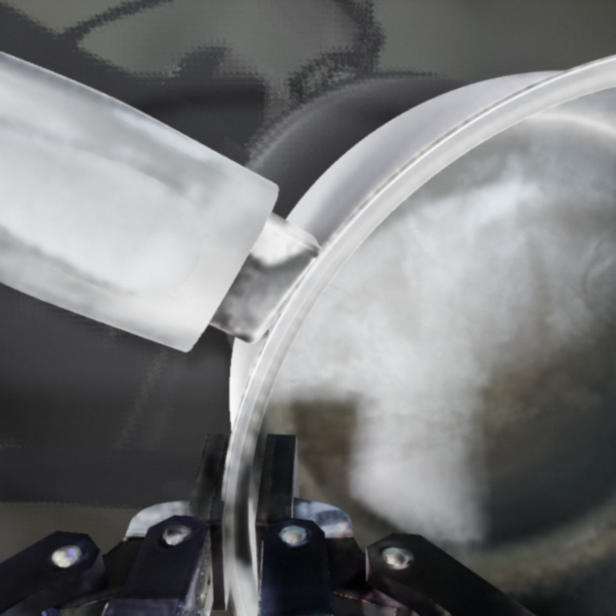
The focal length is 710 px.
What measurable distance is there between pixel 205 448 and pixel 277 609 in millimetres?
57

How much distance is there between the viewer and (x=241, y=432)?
140 millimetres

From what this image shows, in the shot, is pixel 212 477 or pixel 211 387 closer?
pixel 212 477

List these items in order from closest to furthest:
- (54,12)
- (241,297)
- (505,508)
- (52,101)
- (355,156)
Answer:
(52,101) < (241,297) < (355,156) < (54,12) < (505,508)

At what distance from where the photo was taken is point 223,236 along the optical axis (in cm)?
13.2

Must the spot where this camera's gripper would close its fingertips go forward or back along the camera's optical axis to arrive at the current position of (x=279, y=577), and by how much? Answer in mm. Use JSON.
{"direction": "back", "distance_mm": 57}

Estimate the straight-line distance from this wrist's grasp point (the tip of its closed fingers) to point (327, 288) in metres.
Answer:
0.066

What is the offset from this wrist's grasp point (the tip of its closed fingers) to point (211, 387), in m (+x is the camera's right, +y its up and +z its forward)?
(-0.024, 0.009, 0.095)

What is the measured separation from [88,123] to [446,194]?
127 mm

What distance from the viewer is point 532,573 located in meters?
0.261

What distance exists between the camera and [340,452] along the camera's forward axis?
0.239m

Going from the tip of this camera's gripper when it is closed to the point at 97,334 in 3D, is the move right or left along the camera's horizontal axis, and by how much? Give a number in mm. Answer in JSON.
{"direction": "left", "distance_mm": 64}

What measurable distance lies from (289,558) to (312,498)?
0.119 meters

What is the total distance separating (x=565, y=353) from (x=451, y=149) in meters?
0.135

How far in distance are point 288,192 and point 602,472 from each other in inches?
6.01

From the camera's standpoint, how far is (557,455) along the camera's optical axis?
0.834 ft

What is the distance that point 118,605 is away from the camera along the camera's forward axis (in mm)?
107

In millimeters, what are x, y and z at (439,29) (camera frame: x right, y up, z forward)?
(45, 96, 245)

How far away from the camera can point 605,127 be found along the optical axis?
0.216 m

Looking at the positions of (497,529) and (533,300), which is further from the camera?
(497,529)

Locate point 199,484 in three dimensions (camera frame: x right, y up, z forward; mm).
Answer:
(-23, -37, 150)

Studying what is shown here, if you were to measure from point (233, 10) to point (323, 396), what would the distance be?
0.426 ft

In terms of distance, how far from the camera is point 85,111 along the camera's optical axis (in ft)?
0.382

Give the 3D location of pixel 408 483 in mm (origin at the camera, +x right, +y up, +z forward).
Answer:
(35, -61, 247)

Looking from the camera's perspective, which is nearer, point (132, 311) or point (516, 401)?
point (132, 311)

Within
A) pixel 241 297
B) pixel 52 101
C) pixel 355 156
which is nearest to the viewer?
pixel 52 101

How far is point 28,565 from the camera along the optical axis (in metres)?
0.122
